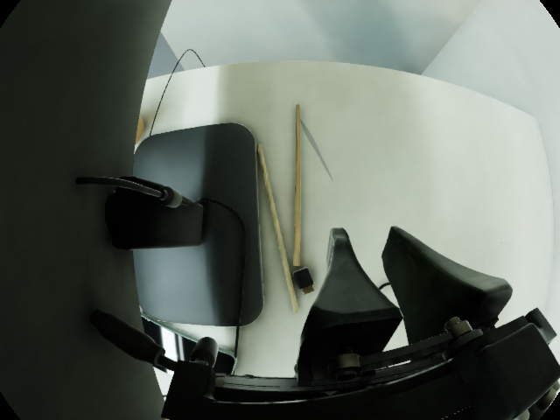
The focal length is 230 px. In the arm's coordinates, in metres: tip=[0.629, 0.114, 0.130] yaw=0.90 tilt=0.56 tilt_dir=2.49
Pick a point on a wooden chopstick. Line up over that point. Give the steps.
Wooden chopstick: pixel (297, 131)
Where the gripper would land: (324, 235)
Gap right in the picture ≈ -0.030 m
Gap up in the picture ≈ 0.114 m
Picture right, in the arm's axes = (cos(yaw), sin(yaw)) = (cos(0.90), sin(0.90)) = (0.622, 0.783)
Picture up, in the arm's axes = (-sin(yaw), cos(yaw)) = (-0.783, 0.622)
Move = gap right * picture right + gap up * picture up = -0.030 * (0.622, 0.783) + 0.114 * (-0.783, 0.622) = (-0.108, 0.047) m
New position = tip + move = (0.629, 0.114) + (-0.108, 0.047) = (0.521, 0.161) m
Length of the move = sqrt((-0.108)^2 + 0.047^2) = 0.118 m
Lined up already (within 0.02 m)? 0.118 >= 0.02, so no
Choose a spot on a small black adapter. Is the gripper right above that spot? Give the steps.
Small black adapter: pixel (306, 277)
Where the gripper would land: (324, 235)
Gap right in the picture ≈ -0.020 m
Gap up in the picture ≈ -0.044 m
Picture right, in the arm's axes = (cos(yaw), sin(yaw)) = (cos(0.90), sin(0.90)) = (0.622, 0.783)
Picture up, in the arm's axes = (-sin(yaw), cos(yaw)) = (-0.783, 0.622)
Move = gap right * picture right + gap up * picture up = -0.020 * (0.622, 0.783) + (-0.044) * (-0.783, 0.622) = (0.022, -0.043) m
New position = tip + move = (0.629, 0.114) + (0.022, -0.043) = (0.651, 0.071) m
Length of the move = sqrt(0.022^2 + (-0.043)^2) = 0.048 m
Lined up (within 0.02 m)? 0.048 >= 0.02, so no
